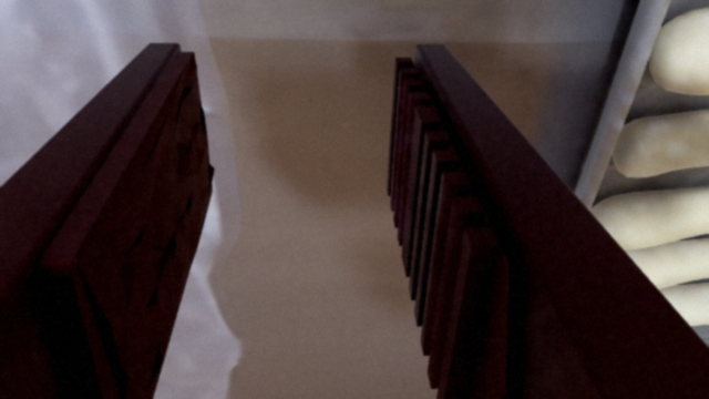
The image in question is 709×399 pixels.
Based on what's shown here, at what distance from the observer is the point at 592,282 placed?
0.107ft

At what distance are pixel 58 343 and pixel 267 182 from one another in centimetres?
25.1

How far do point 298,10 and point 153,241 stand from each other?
7.04 inches

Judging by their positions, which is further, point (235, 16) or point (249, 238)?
point (249, 238)

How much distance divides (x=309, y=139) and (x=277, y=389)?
0.317 m

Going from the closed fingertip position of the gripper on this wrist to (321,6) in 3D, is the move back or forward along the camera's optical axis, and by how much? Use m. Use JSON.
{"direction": "forward", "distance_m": 0.134}

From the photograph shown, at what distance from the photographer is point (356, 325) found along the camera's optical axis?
0.413 metres

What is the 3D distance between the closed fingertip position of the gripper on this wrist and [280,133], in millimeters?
187

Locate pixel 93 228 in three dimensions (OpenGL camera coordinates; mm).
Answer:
(-18, -2, -37)

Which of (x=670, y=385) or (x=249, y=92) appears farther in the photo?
(x=249, y=92)

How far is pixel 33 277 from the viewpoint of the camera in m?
0.033

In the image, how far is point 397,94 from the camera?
7.2 cm

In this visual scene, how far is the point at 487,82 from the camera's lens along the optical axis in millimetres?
243

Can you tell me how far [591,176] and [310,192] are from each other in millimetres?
138

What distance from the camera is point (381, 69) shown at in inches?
9.23

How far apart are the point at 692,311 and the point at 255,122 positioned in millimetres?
308

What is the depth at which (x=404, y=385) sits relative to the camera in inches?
20.02

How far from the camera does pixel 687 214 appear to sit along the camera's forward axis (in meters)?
0.282

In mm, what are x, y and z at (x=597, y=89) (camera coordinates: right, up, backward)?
(110, 50, -249)

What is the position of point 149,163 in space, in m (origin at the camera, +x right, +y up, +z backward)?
(-0.018, 0.003, -0.048)

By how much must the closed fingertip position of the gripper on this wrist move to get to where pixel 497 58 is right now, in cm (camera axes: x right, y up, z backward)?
(6.8, 5.0, -15.6)

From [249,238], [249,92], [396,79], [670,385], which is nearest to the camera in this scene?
[670,385]

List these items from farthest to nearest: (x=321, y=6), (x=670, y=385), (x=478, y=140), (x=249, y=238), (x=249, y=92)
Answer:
(x=249, y=238), (x=249, y=92), (x=321, y=6), (x=478, y=140), (x=670, y=385)

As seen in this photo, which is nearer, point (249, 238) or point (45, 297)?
point (45, 297)

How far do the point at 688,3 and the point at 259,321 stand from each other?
321 millimetres

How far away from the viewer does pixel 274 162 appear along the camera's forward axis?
0.275 metres

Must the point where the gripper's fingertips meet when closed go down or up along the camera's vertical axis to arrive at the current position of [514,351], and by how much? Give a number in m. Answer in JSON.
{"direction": "down", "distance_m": 0.021}
